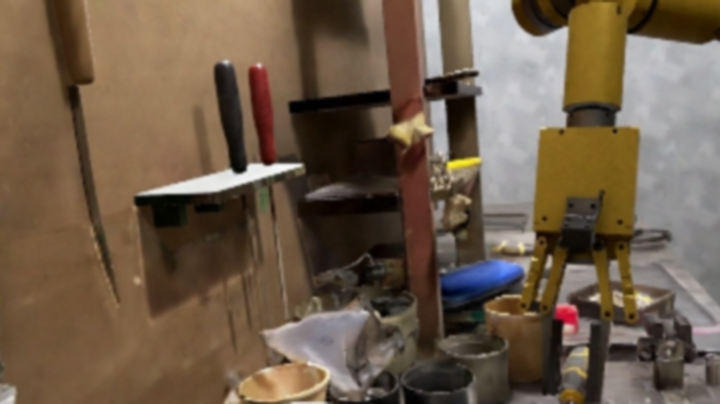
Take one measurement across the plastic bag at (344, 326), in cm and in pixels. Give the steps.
True span ≈ 7.6 cm
Edges: (313, 363), (368, 299)
Apparent span = √((368 − 313)² + (363 − 299)²) = 84 px
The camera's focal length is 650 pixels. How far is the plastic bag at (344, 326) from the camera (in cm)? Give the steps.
Depth = focal length × true span / apparent span = 650 × 7.6 / 84 = 58.8 cm
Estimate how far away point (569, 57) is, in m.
0.588
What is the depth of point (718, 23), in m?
0.679
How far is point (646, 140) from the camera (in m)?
1.735
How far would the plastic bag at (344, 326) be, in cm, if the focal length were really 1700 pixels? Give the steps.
Depth = focal length × true span / apparent span = 1700 × 7.6 / 84 = 153.8 cm
